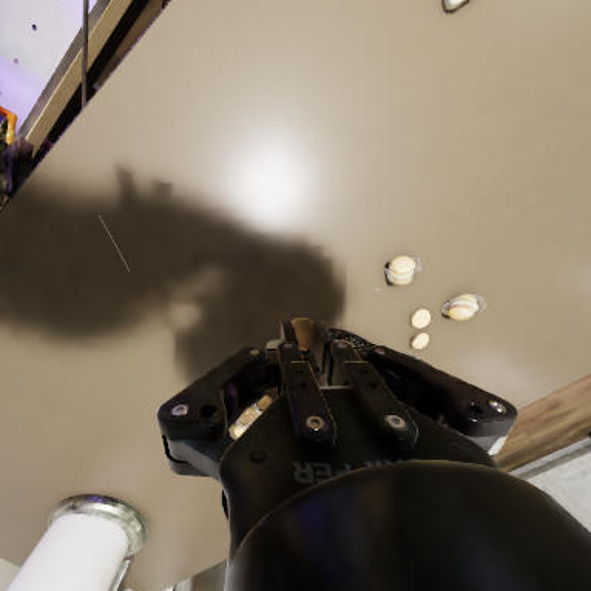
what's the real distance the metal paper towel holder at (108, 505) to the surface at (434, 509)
Around 22 inches.
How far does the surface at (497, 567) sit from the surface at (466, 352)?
approx 15 inches
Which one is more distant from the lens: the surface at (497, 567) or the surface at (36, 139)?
That would be the surface at (36, 139).
